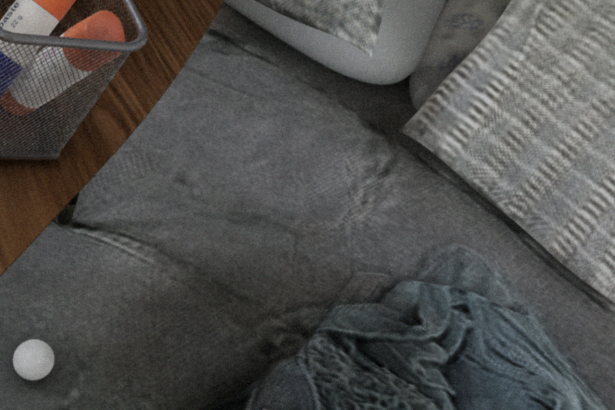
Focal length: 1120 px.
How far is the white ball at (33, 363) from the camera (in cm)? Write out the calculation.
True size ≈ 4.0 cm
Opposite edges: (33, 339), (33, 380)
Size in the image = 380 − 339 = 41 px
Depth = focal length × true size ÷ size in the image = 1120 × 4.0 ÷ 41 = 109.3 cm
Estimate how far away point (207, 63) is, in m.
1.600
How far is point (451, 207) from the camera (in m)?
1.604
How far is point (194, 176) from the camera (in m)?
1.433
